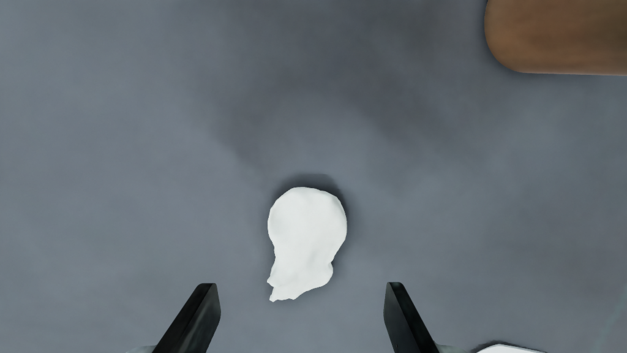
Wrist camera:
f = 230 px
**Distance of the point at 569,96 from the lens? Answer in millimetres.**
~141 mm.

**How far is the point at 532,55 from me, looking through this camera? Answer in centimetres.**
~10.9 cm.

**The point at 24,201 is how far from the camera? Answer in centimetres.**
~15.4 cm.

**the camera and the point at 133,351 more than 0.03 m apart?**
Yes.

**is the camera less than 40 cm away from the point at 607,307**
Yes.

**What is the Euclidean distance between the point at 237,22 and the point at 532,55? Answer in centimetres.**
~15.1 cm.

